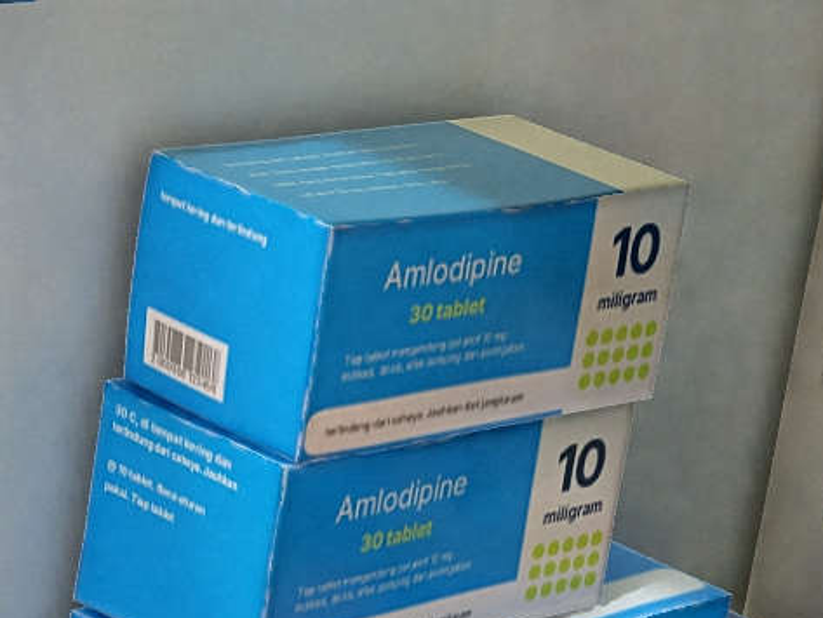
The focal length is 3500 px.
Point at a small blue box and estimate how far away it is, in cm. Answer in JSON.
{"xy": [347, 289], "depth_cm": 54.4}
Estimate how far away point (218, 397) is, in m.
0.56
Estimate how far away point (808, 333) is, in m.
0.72
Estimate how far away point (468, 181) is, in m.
0.58
